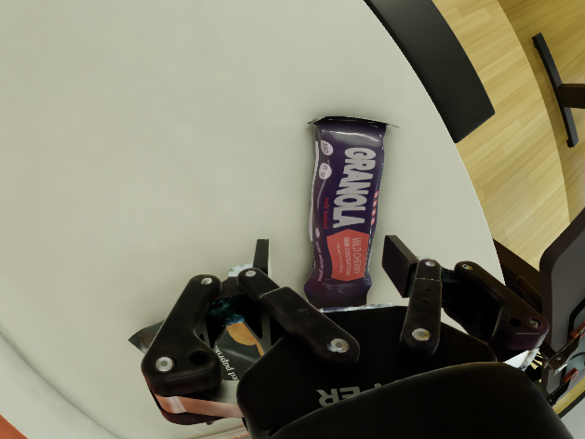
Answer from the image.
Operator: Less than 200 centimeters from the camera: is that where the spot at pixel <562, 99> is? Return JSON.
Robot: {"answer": true}
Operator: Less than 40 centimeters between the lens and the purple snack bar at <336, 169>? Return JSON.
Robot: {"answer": true}
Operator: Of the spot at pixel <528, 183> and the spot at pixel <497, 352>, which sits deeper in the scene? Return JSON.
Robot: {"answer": "spot at pixel <528, 183>"}
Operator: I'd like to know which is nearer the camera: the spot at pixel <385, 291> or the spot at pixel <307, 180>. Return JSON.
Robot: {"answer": "spot at pixel <307, 180>"}
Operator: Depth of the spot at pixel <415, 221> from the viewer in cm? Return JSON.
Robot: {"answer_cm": 20.3}
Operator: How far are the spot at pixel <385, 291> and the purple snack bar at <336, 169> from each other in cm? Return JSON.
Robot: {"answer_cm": 11.4}
